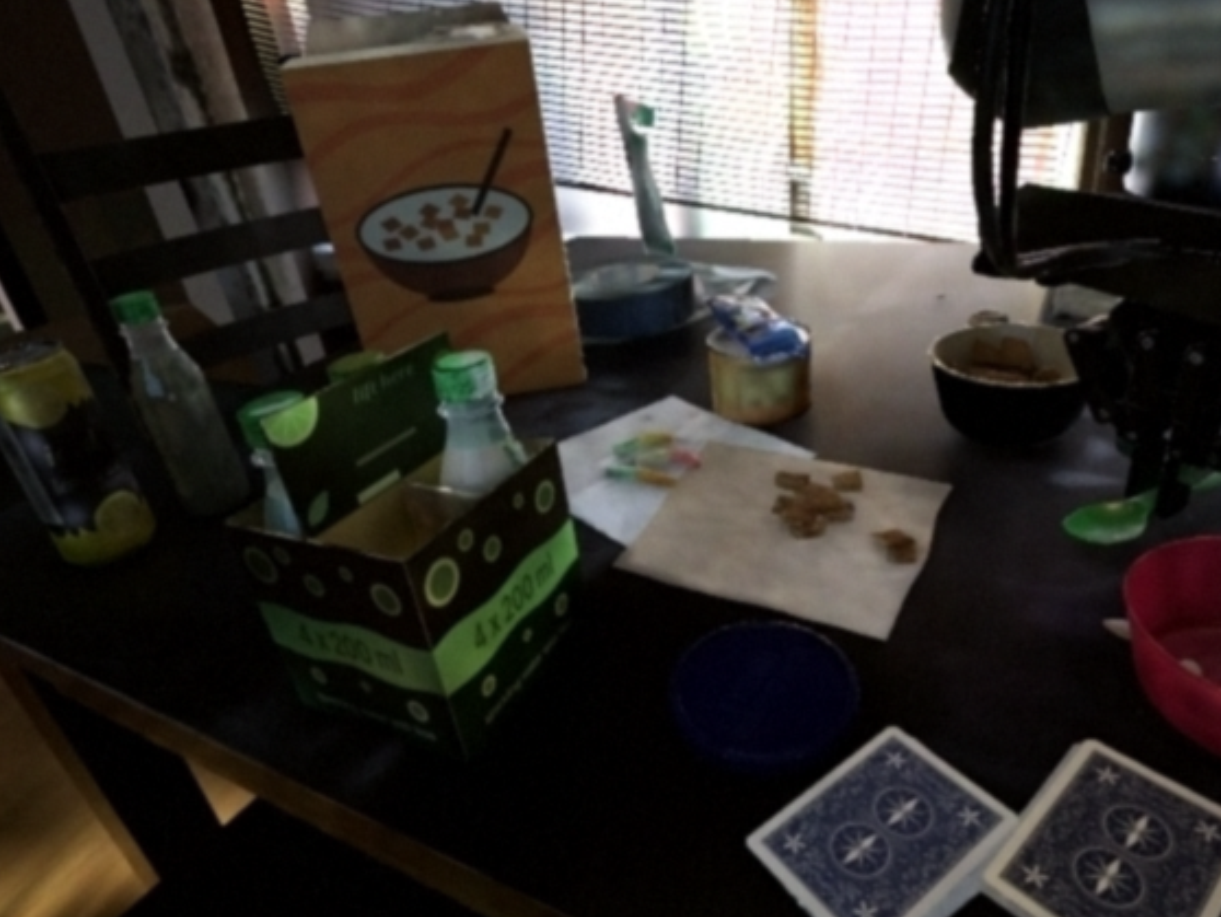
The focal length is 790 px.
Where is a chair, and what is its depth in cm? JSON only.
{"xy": [226, 143], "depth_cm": 114.0}
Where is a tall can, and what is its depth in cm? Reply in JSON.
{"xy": [62, 473], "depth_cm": 51.6}
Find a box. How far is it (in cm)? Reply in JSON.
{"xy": [495, 274], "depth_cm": 68.9}
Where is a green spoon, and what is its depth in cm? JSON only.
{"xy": [1121, 517], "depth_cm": 45.0}
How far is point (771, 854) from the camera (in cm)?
30.5
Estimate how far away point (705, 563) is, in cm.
47.5
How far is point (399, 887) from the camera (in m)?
0.64
